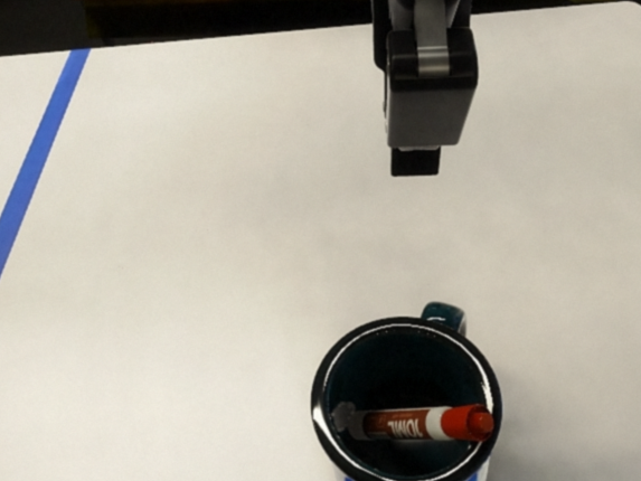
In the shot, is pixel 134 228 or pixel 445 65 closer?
pixel 445 65

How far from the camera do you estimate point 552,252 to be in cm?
53.9

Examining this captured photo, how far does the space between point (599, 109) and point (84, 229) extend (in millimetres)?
475

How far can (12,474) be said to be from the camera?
19.20 inches

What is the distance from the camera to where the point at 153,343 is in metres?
0.536

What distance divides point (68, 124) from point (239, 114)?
0.177 m

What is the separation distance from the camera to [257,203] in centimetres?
60.8

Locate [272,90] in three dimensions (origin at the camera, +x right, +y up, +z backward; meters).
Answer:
(-0.049, 0.153, -0.698)

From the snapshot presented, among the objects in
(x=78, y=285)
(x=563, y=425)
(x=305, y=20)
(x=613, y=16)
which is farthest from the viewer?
(x=305, y=20)

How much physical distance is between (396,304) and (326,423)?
0.538 ft

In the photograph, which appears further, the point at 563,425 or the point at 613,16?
the point at 613,16

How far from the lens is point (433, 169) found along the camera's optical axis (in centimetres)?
30.7

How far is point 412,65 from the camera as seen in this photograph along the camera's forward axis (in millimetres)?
208

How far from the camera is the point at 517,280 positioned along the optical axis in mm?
528

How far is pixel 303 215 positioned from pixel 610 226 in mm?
248

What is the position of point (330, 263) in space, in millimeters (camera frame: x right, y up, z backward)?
(8, -18, -560)

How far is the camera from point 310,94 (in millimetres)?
687
